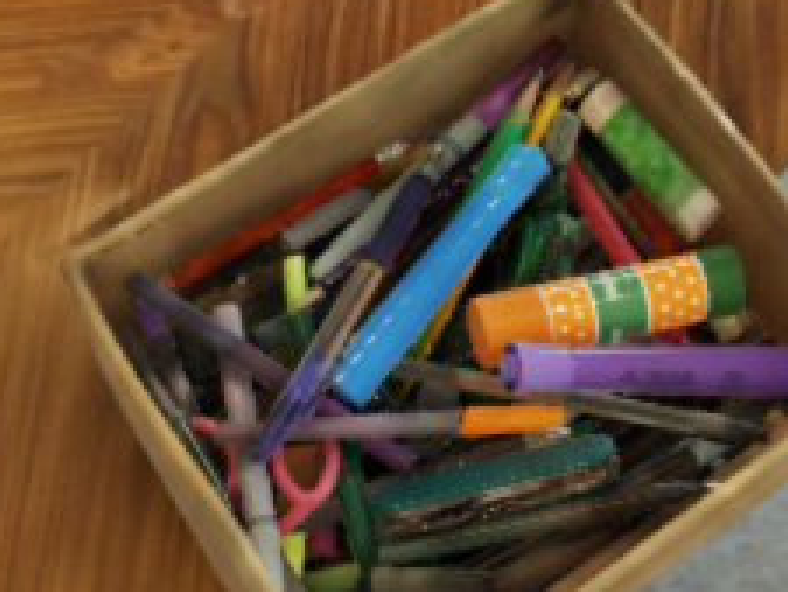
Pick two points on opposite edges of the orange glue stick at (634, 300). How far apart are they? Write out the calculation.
True size ≈ 7.7 cm
Opposite edges: (550, 318), (745, 277)
Apparent size = √((745 − 550)² + (318 − 277)²) = 199 px
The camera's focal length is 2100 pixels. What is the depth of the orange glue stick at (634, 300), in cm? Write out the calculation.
Distance = focal length × true size ÷ apparent size = 2100 × 7.7 ÷ 199 = 81.3 cm
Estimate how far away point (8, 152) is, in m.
0.87
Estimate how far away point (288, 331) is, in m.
0.78
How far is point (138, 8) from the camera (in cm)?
90.5
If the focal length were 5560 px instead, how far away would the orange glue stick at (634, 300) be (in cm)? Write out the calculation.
Distance = focal length × true size ÷ apparent size = 5560 × 7.7 ÷ 199 = 215.1 cm
